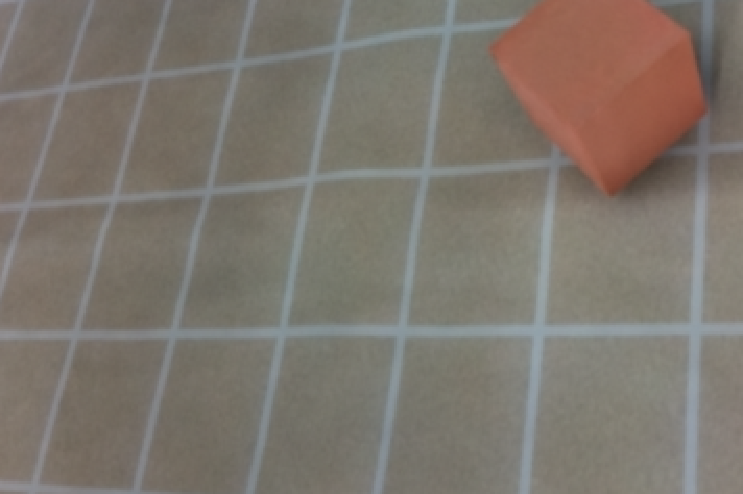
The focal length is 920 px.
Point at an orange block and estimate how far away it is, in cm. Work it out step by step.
Pixel: (625, 99)
Opposite edges: (541, 0), (671, 145)
Size in pixels = √((671 − 541)² + (145 − 0)²) = 195 px
Physical size ≈ 4.8 cm
Distance = focal length × physical size / size in pixels = 920 × 4.8 / 195 = 22.6 cm
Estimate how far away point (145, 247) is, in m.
0.291
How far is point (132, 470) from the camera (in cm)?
26.2
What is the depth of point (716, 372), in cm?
20.9
